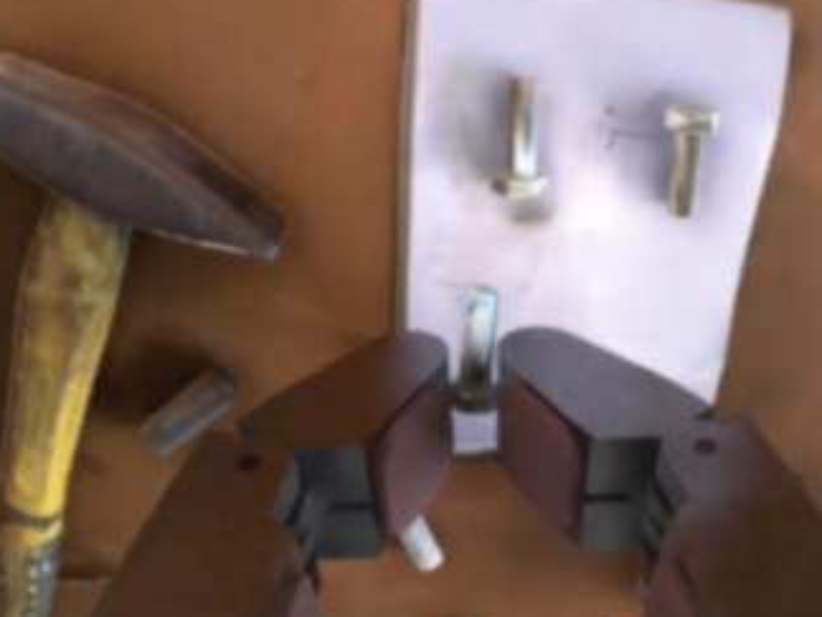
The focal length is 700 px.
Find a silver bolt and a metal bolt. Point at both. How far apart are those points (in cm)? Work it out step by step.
Silver bolt: pixel (483, 300), depth ≈ 16.7 cm
Metal bolt: pixel (506, 184), depth ≈ 17.7 cm
Offset across the image ≈ 3.0 cm
Depth offset = 17.7 - 16.7 = 1.0 cm
Distance = sqrt(offset across the image^2 + depth offset^2) = sqrt(3.0^2 + 1.0^2) = 3.2 cm
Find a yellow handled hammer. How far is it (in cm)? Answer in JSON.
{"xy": [100, 158], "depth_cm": 16.4}
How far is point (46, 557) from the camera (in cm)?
24.5
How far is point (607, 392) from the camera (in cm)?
14.8
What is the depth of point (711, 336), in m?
0.213
